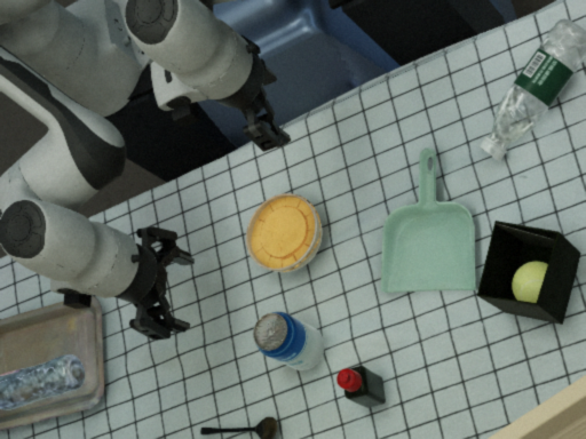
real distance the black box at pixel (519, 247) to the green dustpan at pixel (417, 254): 15 centimeters.
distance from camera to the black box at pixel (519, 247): 199 centimeters.
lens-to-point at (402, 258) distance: 208 centimeters.
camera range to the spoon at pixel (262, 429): 211 centimeters.
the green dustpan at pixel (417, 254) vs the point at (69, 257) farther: The green dustpan at pixel (417, 254).
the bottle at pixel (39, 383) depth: 226 centimeters.
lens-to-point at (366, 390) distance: 197 centimeters.
